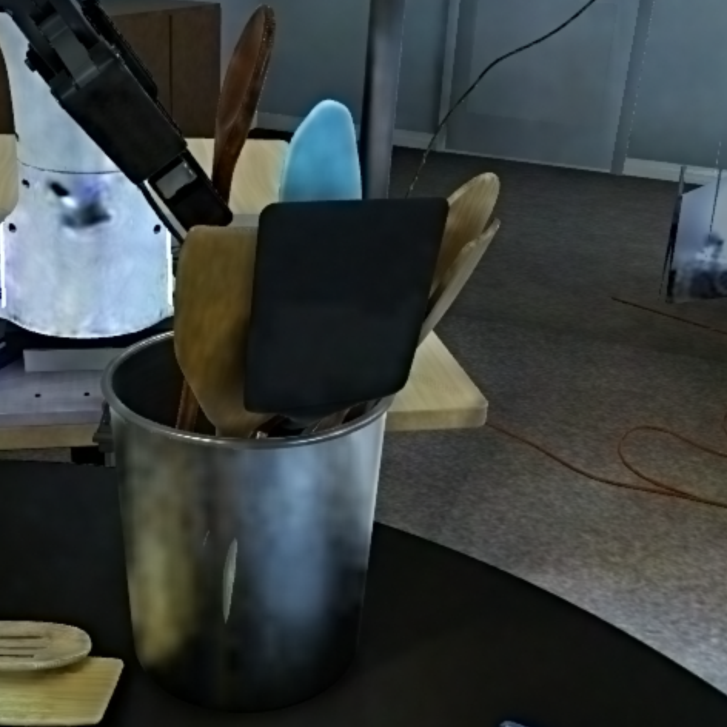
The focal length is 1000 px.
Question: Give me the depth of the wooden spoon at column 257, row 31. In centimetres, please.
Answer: 43.7

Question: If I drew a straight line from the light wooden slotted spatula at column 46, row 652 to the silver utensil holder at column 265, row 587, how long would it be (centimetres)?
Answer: 13.5

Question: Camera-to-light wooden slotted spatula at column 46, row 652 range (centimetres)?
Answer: 51.5

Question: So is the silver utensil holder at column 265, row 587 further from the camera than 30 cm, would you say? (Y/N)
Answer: Y

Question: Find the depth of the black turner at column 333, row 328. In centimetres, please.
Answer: 38.1

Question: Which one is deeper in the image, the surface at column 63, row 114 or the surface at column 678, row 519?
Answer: surface at column 678, row 519

